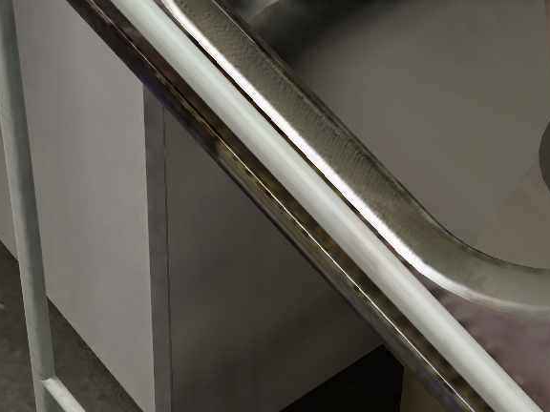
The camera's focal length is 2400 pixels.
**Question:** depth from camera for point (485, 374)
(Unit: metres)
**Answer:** 1.14 m

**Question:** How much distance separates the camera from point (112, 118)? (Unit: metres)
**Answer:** 1.77 m

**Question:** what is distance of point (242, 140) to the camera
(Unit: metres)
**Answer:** 1.23 m

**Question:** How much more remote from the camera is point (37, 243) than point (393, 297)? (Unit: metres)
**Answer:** 0.50 m

